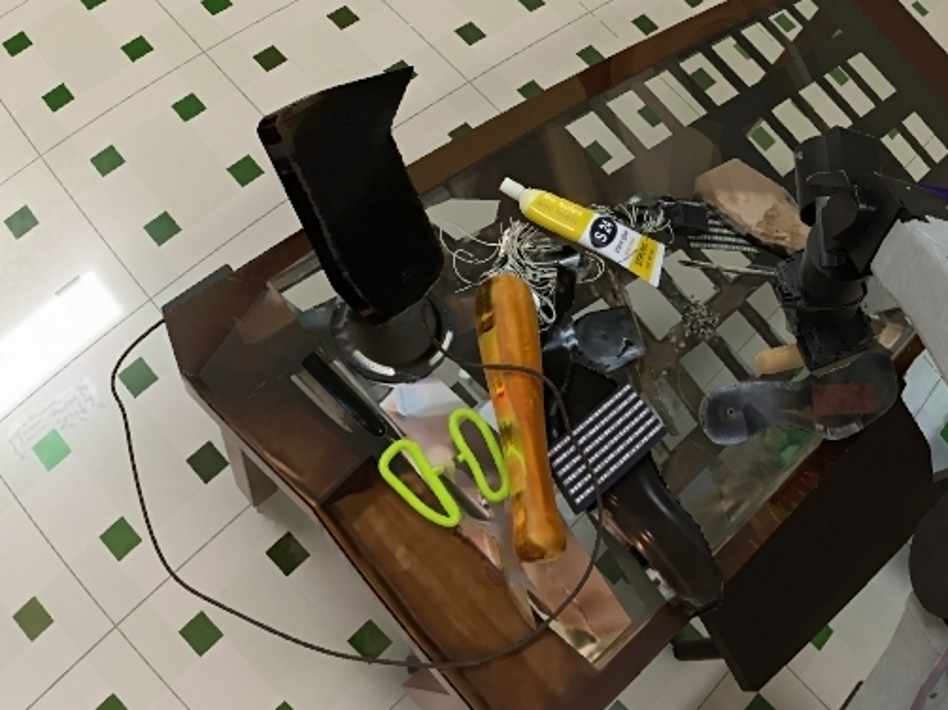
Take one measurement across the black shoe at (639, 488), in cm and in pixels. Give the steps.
True size ≈ 22.8 cm
Endpoints: (591, 368), (692, 617)
Size in pixels = sqrt((692 - 591)^2 + (617 - 368)^2) = 269 px
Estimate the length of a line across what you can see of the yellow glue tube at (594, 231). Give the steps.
True size ≈ 14.4 cm
Endpoints: (525, 195), (660, 266)
Size in pixels = sqrt((660 - 525)^2 + (266 - 195)^2) = 153 px
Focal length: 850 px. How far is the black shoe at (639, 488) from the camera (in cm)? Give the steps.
Distance from the camera = focal length * true size / size in pixels = 850 * 22.8 / 269 = 72.0 cm
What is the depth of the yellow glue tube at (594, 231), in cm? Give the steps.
Distance from the camera = focal length * true size / size in pixels = 850 * 14.4 / 153 = 80.0 cm
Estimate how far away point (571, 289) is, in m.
0.754
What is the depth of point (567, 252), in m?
0.760
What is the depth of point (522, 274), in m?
0.741
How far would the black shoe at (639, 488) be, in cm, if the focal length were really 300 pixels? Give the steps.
Distance from the camera = focal length * true size / size in pixels = 300 * 22.8 / 269 = 25.4 cm
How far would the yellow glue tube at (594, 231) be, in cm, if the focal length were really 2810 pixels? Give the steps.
Distance from the camera = focal length * true size / size in pixels = 2810 * 14.4 / 153 = 264.5 cm
